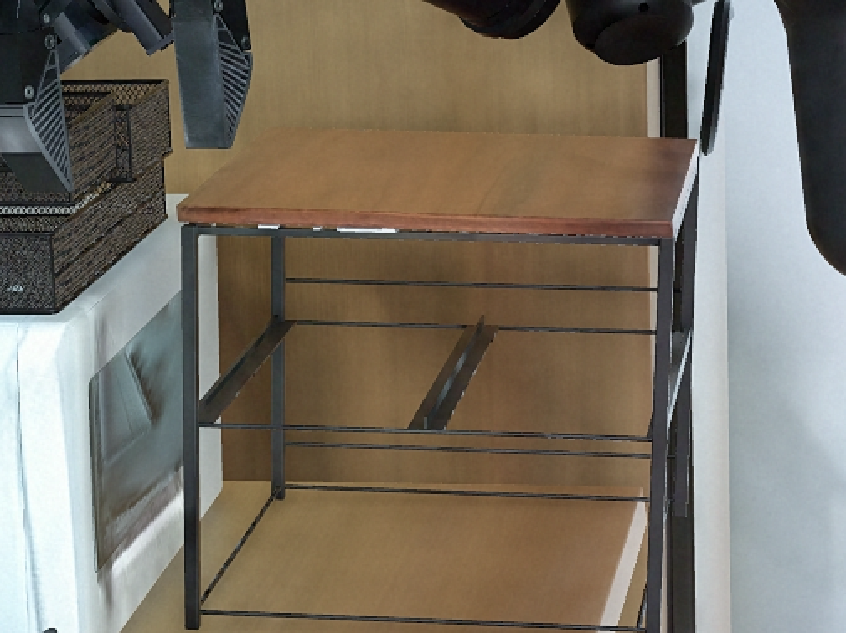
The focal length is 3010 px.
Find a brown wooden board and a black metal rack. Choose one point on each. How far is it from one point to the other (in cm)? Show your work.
Brown wooden board: at (419, 188), depth ≈ 186.8 cm
Black metal rack: at (436, 412), depth ≈ 186.4 cm
Offset in the image plane ≈ 14.0 cm
Depth offset = 186.8 − 186.4 = 0.4 cm
Total distance = √(offset in the image plane² + depth offset²) = √(14.0² + 0.4²) = 14.0 cm
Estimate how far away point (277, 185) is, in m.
1.88
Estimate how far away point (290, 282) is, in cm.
212.2
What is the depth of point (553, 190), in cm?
186.3
